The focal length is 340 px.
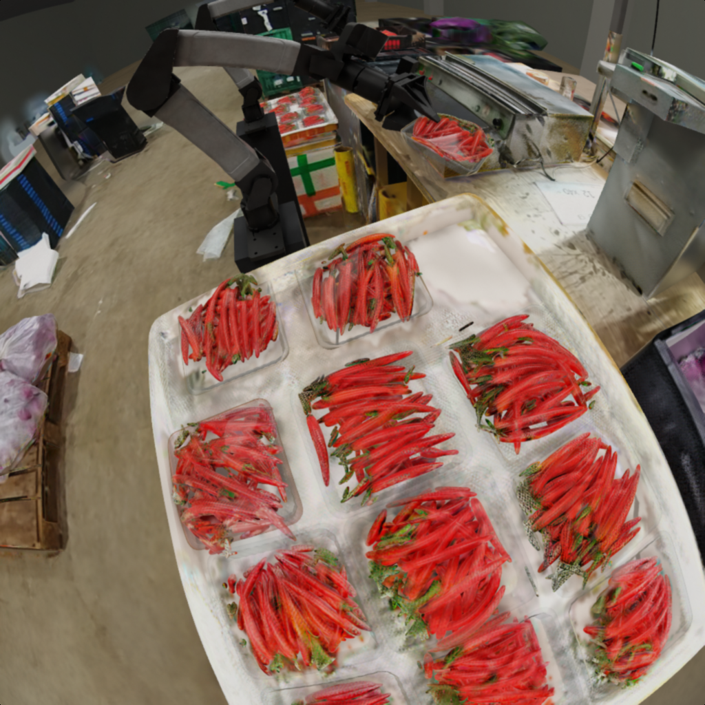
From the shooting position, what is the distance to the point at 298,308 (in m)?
0.376

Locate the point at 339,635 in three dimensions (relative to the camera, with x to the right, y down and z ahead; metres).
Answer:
(-0.010, 0.224, 0.208)

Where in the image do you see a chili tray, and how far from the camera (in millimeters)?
(467, 140), 400 millimeters

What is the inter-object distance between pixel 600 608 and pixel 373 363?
0.307 m

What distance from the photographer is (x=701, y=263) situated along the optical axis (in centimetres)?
48.3

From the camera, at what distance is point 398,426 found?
27.5cm

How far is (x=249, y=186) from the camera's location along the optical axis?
532 mm

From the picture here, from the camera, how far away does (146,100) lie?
32.2 centimetres

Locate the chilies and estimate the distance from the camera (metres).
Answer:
[465,595], 0.206 metres

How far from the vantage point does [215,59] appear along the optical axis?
331 mm

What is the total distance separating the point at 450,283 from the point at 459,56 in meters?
0.985

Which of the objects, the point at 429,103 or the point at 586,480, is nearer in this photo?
the point at 586,480

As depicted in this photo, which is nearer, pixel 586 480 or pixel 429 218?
pixel 586 480

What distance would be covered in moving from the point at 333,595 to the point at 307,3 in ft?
4.069

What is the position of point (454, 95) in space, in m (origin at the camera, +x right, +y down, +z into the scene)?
(0.271, -0.682, 0.705)

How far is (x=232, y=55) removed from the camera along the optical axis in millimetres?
336

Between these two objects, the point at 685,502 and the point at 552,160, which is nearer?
the point at 685,502

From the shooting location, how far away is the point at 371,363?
0.313 meters

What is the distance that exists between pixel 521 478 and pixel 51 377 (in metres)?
2.024
